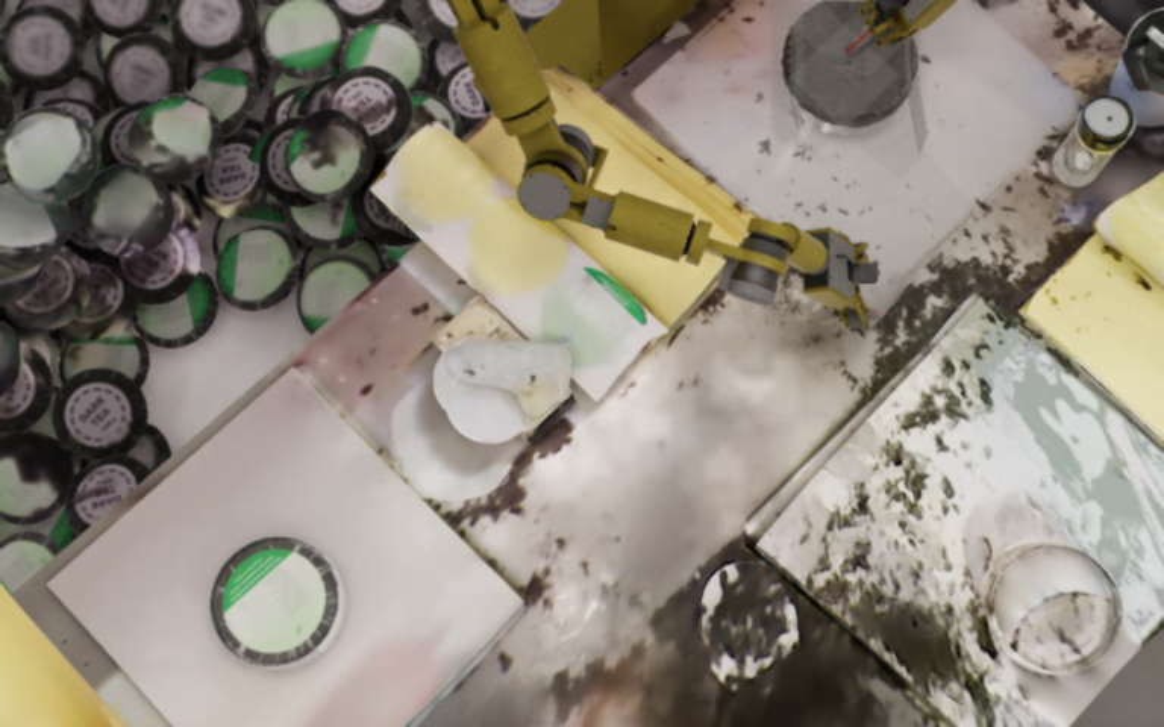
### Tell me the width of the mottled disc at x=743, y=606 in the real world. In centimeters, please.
The mottled disc at x=743, y=606: about 15 centimeters.

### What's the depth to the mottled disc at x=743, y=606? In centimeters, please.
I'd estimate 222 centimeters.

